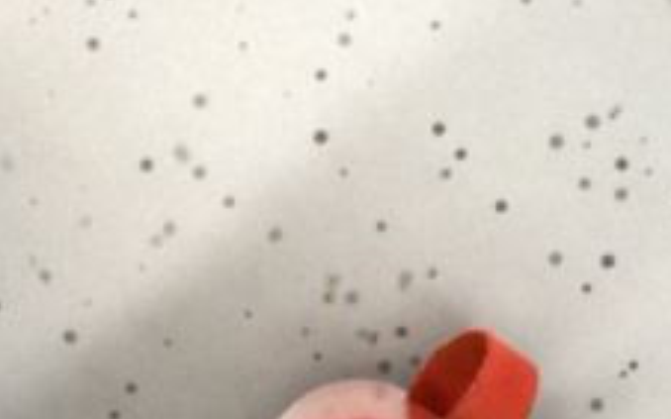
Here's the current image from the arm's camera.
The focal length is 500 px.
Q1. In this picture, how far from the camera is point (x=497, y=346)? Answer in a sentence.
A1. The depth at point (x=497, y=346) is 88 millimetres.

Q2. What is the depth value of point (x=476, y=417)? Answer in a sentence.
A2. From the lens, point (x=476, y=417) is about 81 millimetres away.

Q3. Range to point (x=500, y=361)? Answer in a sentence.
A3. From the viewpoint of this photo, point (x=500, y=361) is 85 millimetres away.

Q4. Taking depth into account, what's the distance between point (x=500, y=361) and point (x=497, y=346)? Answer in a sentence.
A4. The Euclidean distance from point (x=500, y=361) to point (x=497, y=346) measures 3 millimetres.

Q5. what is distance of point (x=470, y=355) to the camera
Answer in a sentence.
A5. Along the camera's viewing axis, point (x=470, y=355) is 105 millimetres out.

